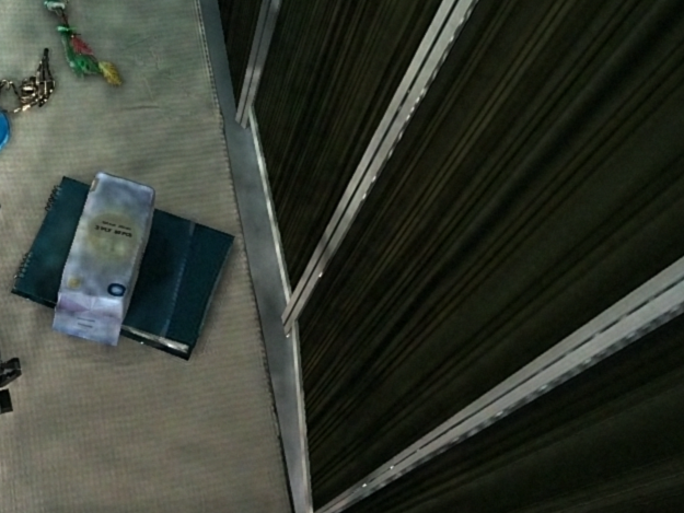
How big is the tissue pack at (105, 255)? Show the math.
True span ≈ 24.7 cm
Opposite edges: (82, 336), (127, 179)
Span in pixels = √((127 - 82)² + (336 - 179)²) = 163 px
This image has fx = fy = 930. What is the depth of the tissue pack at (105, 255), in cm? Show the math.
Depth = focal length × true span / span in pixels = 930 × 24.7 / 163 = 140.9 cm
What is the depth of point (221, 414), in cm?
145.6
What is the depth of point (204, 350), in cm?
148.4
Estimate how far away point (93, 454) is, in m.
1.38
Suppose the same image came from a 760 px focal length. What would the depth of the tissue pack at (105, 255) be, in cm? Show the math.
Depth = focal length × true span / span in pixels = 760 × 24.7 / 163 = 115.2 cm
